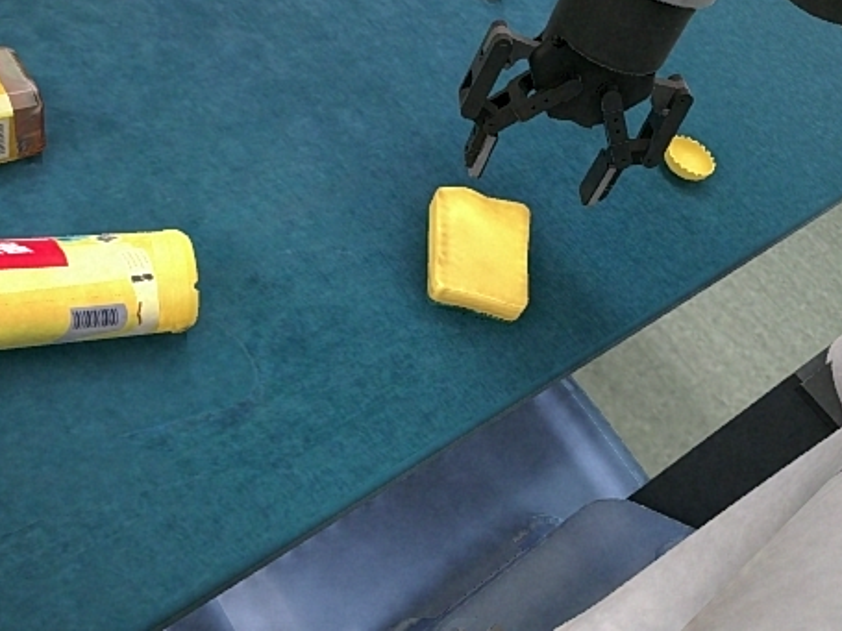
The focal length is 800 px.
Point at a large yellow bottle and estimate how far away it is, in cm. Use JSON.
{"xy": [56, 293], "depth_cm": 41.7}
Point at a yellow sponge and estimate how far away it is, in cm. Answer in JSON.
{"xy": [470, 228], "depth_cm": 58.2}
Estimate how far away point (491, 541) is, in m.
0.855
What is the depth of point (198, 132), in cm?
58.8
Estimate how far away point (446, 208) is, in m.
0.586
